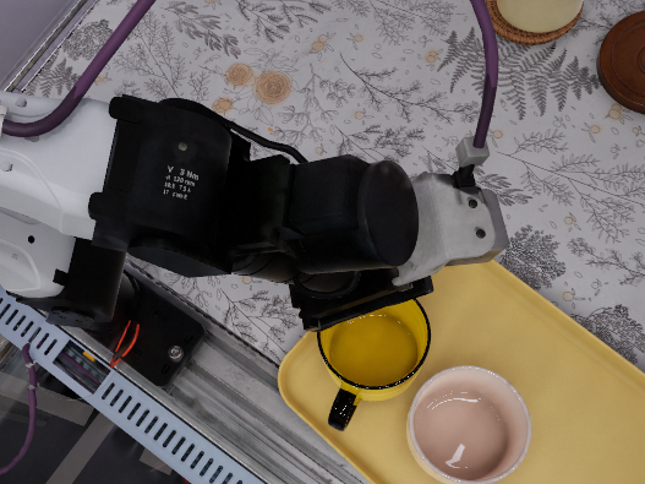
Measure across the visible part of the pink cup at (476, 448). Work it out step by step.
Physical size: about 8.6 cm
Edge pixels: (442, 482), (525, 403)
Size in the image = sqrt((525 - 442)^2 + (482 - 403)^2) = 115 px
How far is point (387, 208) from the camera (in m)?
0.377
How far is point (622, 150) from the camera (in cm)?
67.5
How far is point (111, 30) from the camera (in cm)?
80.7
